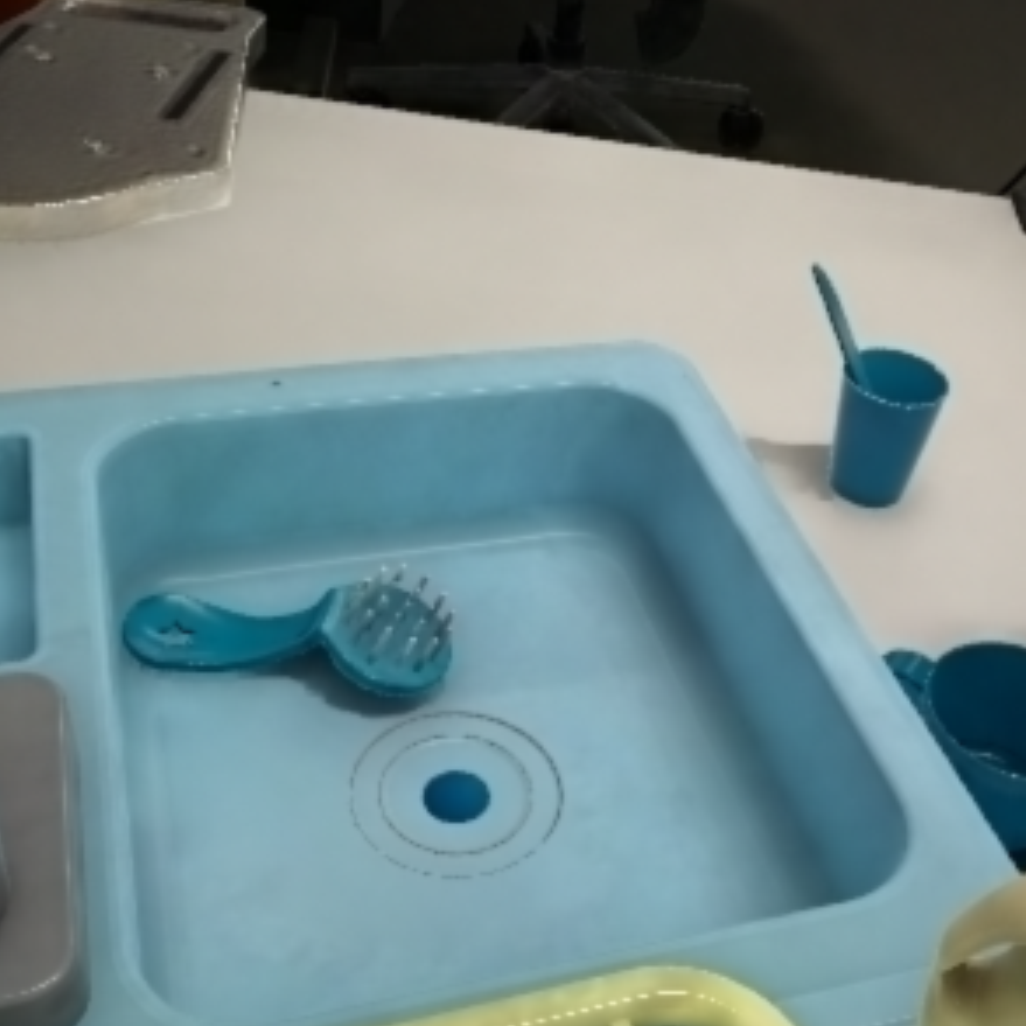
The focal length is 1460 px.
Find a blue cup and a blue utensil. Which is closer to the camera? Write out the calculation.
Blue cup: at (891, 439), depth ≈ 55.9 cm
Blue utensil: at (414, 660), depth ≈ 41.9 cm
Depths: 41.9 < 55.9
Closer: blue utensil
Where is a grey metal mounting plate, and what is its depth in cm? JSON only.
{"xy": [148, 124], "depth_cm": 73.8}
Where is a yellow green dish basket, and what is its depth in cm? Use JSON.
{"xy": [551, 1017], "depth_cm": 27.0}
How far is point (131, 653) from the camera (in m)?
0.417
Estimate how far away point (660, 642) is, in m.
0.449
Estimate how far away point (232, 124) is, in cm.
74.9
